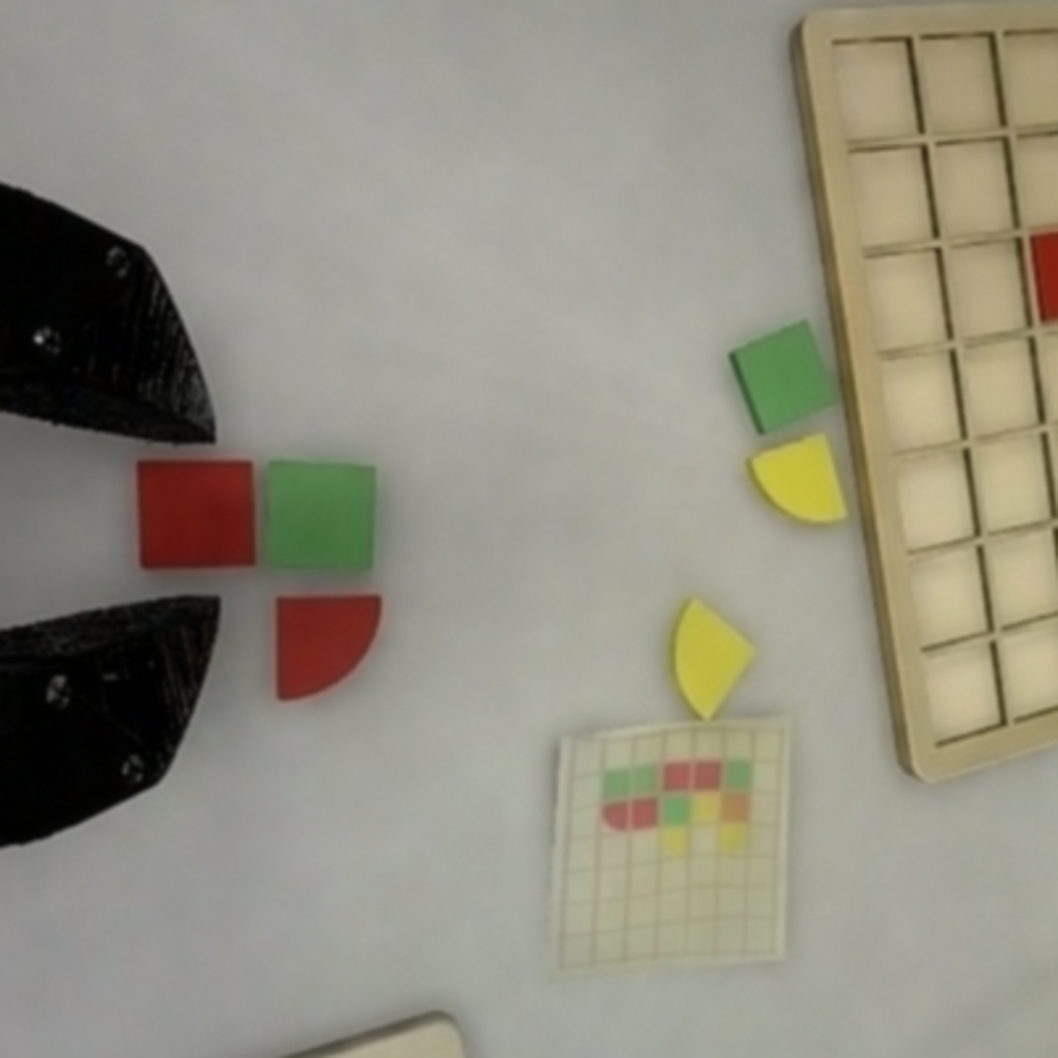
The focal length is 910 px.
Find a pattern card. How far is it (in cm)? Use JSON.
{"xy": [685, 872], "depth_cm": 25.1}
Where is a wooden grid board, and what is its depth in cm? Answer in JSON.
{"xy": [1046, 535], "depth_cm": 27.8}
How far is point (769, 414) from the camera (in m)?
0.25
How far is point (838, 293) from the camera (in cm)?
25.2
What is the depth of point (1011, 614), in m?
0.28
